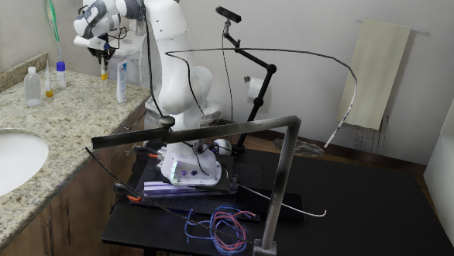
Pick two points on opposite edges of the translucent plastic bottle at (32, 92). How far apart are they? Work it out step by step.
Actual size ≈ 13.7 cm
Endpoints: (32, 74), (32, 107)
Apparent size = 107 - 74 = 33 px
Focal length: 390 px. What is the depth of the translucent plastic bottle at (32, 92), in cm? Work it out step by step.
Distance = focal length * actual size / apparent size = 390 * 13.7 / 33 = 161.9 cm
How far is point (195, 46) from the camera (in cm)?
301.3
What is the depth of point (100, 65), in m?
2.496
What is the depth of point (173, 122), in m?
0.833
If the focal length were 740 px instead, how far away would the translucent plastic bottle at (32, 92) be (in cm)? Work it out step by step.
Distance = focal length * actual size / apparent size = 740 * 13.7 / 33 = 307.2 cm
